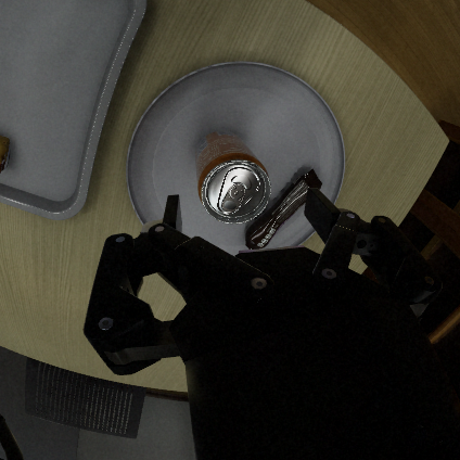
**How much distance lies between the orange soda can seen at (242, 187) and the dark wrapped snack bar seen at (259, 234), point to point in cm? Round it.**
14 centimeters.

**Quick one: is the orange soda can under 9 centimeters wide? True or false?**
True.

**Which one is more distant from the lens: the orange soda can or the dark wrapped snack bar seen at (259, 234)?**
The dark wrapped snack bar.

